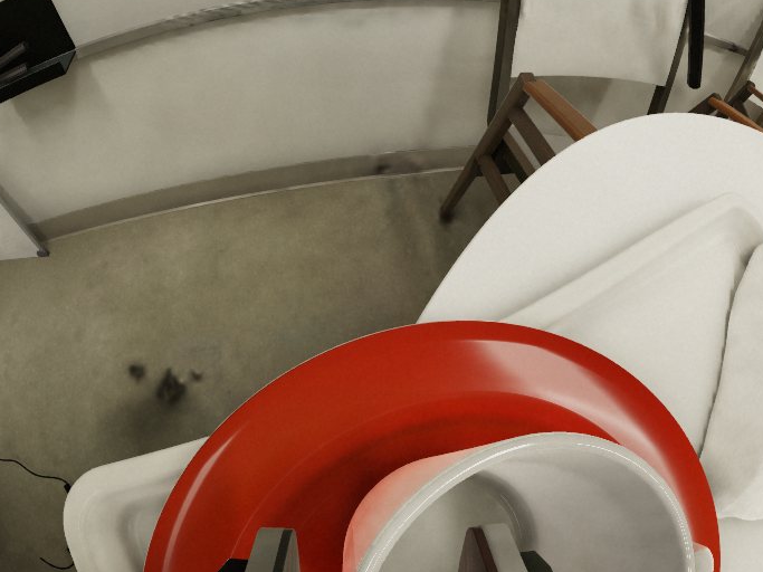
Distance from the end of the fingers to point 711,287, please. 10.5 in.
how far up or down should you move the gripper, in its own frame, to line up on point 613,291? 1.2 in up.
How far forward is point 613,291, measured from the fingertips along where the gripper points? 4.9 in.
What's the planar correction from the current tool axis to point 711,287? 8.7 in right, 1.2 in up.
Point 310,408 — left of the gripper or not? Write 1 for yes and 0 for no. 1
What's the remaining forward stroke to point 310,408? 3.2 in.
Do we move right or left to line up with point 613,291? Right.
